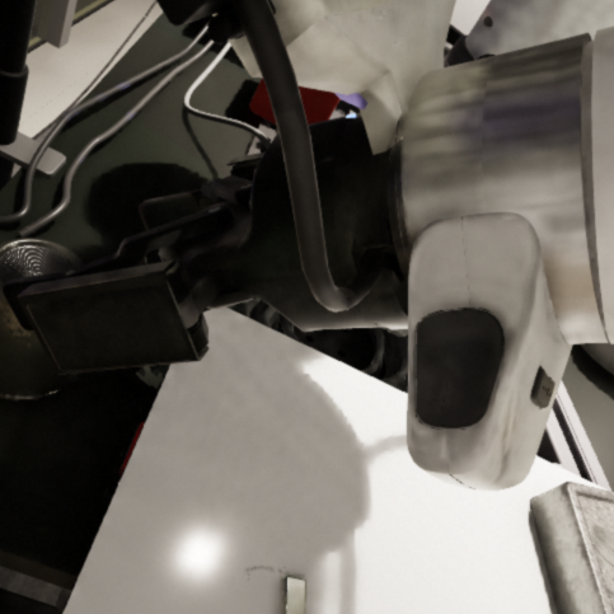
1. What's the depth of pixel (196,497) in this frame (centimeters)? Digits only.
28.1
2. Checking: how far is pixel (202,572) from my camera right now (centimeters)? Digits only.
26.2
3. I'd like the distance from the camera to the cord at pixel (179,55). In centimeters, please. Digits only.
64.1
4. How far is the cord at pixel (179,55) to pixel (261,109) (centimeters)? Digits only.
10.3
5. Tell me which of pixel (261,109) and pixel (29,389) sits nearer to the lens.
pixel (29,389)
